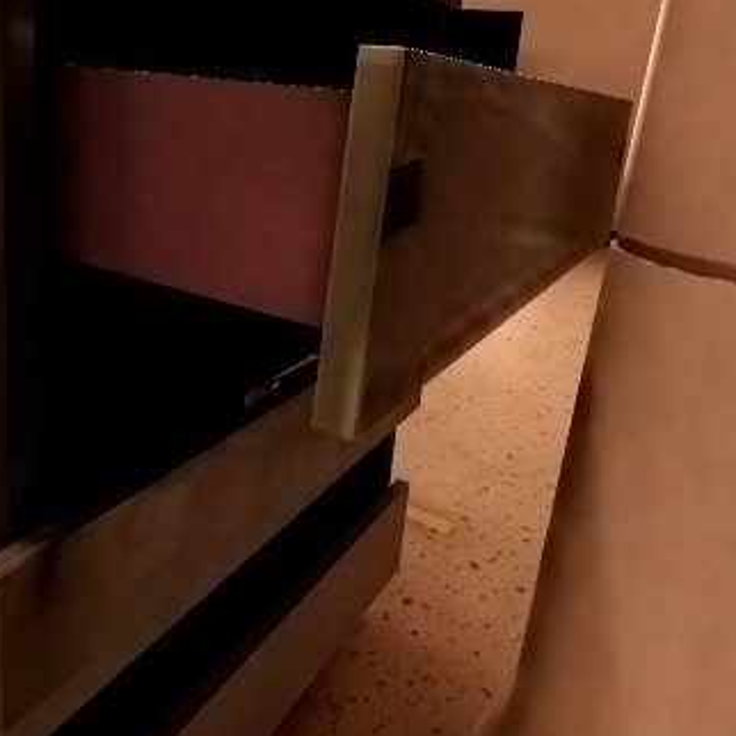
| more distant: the drawer seen at <426, 170> or pixel <595, 398> | Pixel <595, 398>. |
| more distant: pixel <517, 506> or pixel <1, 181> | Pixel <517, 506>. |
| depth of pixel <689, 364> | 41.9 cm. |
| est. distance pixel <517, 506> to pixel <696, 497> | 104.9 cm. |
| pixel <622, 289> camera range | 44.7 cm. |
